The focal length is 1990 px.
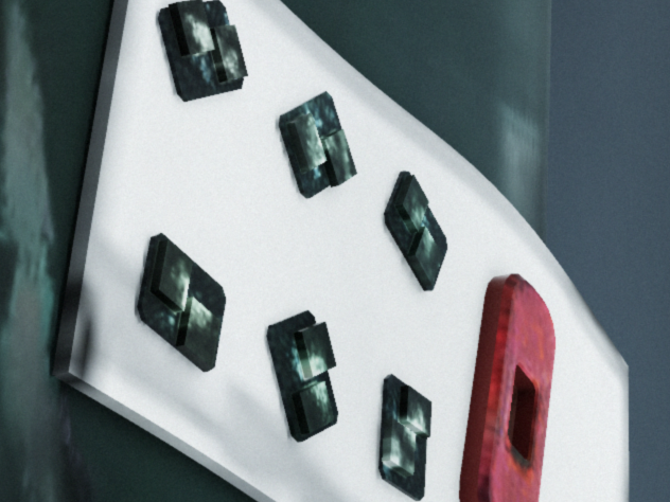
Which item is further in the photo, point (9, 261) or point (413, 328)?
point (413, 328)

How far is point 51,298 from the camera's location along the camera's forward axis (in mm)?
291

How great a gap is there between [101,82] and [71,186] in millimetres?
20

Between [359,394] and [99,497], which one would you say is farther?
[359,394]

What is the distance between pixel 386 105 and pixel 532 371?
0.07 m

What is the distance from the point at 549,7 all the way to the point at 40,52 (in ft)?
0.67

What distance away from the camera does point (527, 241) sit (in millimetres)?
434

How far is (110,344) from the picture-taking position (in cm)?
29.6

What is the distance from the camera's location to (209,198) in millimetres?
327

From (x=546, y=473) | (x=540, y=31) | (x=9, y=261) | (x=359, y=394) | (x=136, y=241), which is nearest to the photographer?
(x=9, y=261)

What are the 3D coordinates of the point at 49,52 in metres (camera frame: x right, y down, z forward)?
(-0.043, -0.030, 0.302)

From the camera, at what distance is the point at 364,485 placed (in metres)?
0.35

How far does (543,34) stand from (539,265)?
0.213ft

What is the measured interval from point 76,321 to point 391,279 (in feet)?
0.33

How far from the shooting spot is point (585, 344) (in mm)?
453

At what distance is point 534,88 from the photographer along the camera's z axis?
463 millimetres

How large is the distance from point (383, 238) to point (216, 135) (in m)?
0.06

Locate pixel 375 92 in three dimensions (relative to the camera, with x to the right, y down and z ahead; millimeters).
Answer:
(8, -31, 385)

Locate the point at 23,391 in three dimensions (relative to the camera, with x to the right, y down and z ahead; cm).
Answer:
(-4.4, 2.0, 28.2)

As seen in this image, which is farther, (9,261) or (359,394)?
(359,394)

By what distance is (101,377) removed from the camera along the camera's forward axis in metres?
0.29

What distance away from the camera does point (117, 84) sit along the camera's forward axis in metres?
0.31

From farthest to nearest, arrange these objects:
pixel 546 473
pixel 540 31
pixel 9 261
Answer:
pixel 540 31 > pixel 546 473 > pixel 9 261
